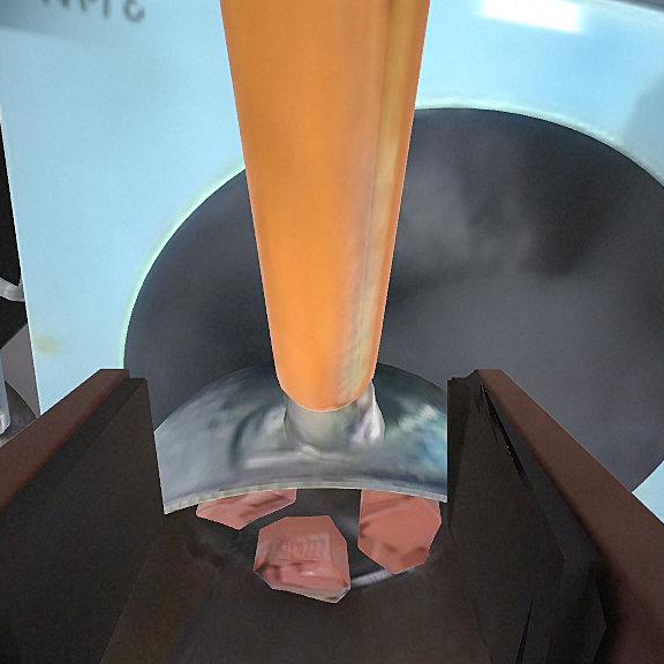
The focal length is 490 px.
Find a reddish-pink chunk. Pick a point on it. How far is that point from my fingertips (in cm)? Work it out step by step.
Where the fingertips would meet: at (302, 450), depth ≈ 7.6 cm
Reddish-pink chunk: at (307, 545), depth ≈ 23.6 cm
Ahead = object depth - fingertip depth = 23.6 - 7.6 = 16.0 cm
Right of the fingertips ≈ -0.5 cm
Down from the fingertips ≈ 8.4 cm
Distance = sqrt(ahead^2 + right^2 + down^2) = sqrt(16.0^2 + (-0.5)^2 + 8.4^2) = 18.1 cm
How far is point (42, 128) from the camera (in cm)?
15.6
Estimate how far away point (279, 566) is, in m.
0.233
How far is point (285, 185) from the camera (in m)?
0.067
